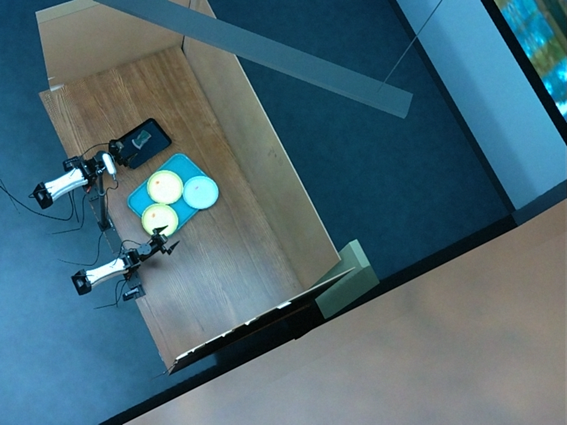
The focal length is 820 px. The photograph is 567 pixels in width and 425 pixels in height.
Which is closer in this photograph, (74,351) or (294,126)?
(74,351)

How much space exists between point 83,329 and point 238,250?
3.691 feet

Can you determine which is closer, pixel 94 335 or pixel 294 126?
pixel 94 335

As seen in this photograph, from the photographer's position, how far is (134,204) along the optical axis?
4.227 m

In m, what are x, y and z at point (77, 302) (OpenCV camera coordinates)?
(-1.196, 0.520, 4.752)

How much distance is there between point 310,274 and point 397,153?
1.653 meters

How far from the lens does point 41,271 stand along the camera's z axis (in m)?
4.764

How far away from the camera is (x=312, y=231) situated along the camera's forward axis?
12.352 feet

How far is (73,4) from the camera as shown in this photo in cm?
367.2

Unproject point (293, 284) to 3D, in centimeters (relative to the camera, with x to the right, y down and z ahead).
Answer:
(5.2, 37.5, 427.0)

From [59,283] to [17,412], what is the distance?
751 mm

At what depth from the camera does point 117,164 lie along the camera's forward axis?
427.5cm

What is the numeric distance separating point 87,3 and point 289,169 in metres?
1.186

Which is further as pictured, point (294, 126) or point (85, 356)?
point (294, 126)

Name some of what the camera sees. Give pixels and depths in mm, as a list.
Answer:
- rimmed plate (196, 189): 4304 mm
- teal tray (183, 162): 4343 mm

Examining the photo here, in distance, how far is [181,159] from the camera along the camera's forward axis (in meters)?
4.347

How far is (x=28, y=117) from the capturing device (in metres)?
5.013

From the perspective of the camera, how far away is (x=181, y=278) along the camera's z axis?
164.05 inches
